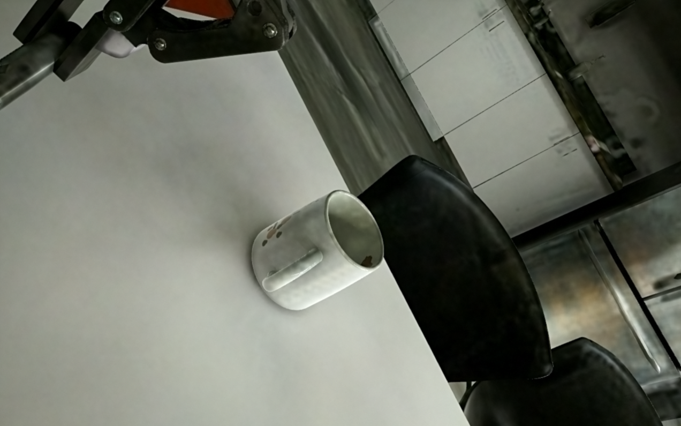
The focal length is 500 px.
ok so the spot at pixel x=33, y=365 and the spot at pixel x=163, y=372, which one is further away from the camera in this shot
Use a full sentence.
Seen from the camera, of the spot at pixel x=33, y=365 and the spot at pixel x=163, y=372 the further one is the spot at pixel x=163, y=372.
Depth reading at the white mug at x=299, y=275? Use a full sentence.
The distance from the camera to the white mug at x=299, y=275 is 424 millimeters.
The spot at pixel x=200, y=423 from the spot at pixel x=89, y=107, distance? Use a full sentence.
The spot at pixel x=200, y=423 and the spot at pixel x=89, y=107 are 286 millimeters apart.
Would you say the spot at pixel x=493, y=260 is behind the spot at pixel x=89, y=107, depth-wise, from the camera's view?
yes
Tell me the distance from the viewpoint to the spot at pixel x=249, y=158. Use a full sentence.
Relative to the camera, the spot at pixel x=249, y=158 sits at a depth of 578 millimeters.
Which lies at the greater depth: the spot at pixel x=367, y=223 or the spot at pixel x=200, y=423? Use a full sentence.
Given the spot at pixel x=367, y=223 and the spot at pixel x=200, y=423, the farther one from the lens is the spot at pixel x=367, y=223.
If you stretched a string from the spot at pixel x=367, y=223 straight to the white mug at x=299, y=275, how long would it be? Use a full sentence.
Measured in 3D, the distance from the spot at pixel x=367, y=223 to the white mug at x=299, y=275 is 123 millimeters.
